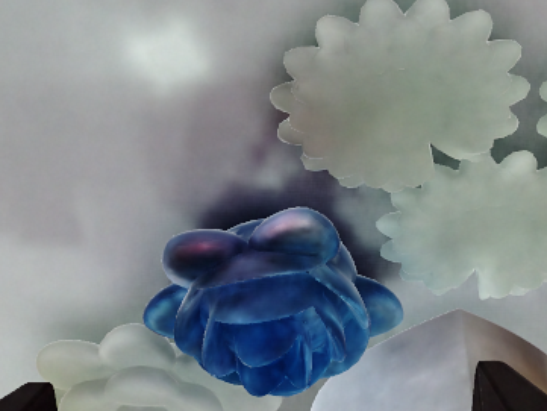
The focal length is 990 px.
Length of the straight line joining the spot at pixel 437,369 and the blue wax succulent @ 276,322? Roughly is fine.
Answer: 0.03 m.
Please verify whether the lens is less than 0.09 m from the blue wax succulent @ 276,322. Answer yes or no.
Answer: No.
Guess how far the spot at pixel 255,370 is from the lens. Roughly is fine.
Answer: 0.13 m.
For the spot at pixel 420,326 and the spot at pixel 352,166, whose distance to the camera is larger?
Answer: The spot at pixel 420,326.
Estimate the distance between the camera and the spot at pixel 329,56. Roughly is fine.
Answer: 0.10 m.
